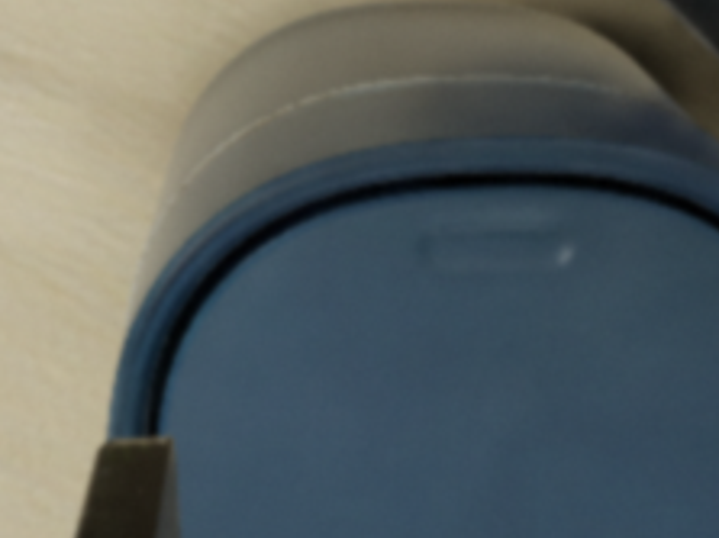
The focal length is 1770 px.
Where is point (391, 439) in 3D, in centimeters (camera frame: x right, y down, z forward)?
(0.6, 2.9, 30.4)

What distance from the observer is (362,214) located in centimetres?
29.1

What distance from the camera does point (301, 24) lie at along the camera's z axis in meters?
0.41

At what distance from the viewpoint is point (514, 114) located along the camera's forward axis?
0.990 ft

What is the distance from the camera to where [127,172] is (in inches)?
16.92

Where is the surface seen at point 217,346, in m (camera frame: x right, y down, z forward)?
(-0.024, 0.013, 0.298)

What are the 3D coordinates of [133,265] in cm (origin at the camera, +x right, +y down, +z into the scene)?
(-5.6, -0.1, 43.7)

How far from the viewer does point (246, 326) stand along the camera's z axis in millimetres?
297

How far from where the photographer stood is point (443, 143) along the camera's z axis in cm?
28.7

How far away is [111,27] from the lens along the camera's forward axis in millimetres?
419

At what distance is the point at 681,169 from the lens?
0.29 metres

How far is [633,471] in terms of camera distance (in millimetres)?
308
